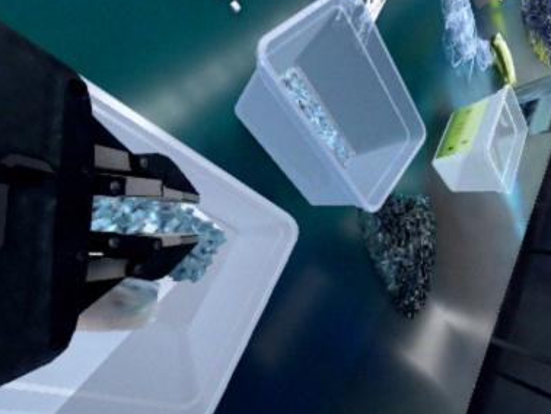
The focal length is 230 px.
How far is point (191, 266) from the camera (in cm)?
25.6
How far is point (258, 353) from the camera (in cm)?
31.8
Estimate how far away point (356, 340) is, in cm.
41.4
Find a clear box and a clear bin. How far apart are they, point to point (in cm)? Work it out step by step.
Clear box: pixel (473, 139), depth ~ 48.0 cm
Clear bin: pixel (344, 89), depth ~ 32.9 cm
Difference in the image plane ~ 30.2 cm
Depth difference = 48.0 - 32.9 = 15.1 cm
Distance = sqrt(difference in the image plane**2 + depth difference**2) = sqrt(30.2**2 + 15.1**2) = 33.8 cm
